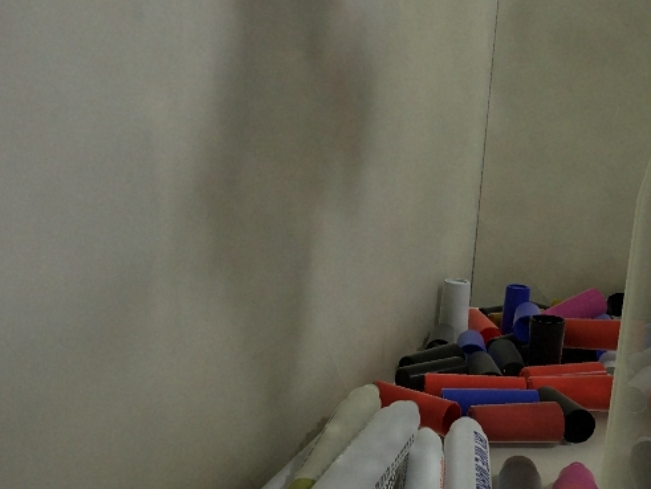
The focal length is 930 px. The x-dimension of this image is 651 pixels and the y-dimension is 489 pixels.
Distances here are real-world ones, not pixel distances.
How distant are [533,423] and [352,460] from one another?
0.135 m

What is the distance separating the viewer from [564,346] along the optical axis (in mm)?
505

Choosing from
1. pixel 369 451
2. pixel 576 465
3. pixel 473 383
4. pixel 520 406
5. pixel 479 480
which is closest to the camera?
pixel 369 451

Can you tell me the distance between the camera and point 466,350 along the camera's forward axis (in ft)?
1.769

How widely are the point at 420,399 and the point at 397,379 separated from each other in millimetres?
51

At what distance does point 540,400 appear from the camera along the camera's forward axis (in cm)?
44.0

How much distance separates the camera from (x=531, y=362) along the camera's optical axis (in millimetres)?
492

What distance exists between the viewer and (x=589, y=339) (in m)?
0.498

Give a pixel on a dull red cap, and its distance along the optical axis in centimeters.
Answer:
[497, 420], 40.6 centimeters

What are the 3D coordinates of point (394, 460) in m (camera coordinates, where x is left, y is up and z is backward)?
(-0.024, -0.074, -0.320)

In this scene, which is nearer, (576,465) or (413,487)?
(413,487)

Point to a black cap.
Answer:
(550, 333)

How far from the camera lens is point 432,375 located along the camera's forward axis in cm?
45.3

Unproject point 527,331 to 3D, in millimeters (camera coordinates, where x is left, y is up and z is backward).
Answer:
(-113, -49, -533)

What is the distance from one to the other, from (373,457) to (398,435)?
0.088 ft

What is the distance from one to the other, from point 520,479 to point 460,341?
0.623 ft

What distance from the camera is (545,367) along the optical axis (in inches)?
18.72

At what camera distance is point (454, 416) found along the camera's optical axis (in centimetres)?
42.2

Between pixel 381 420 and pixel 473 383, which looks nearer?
pixel 381 420
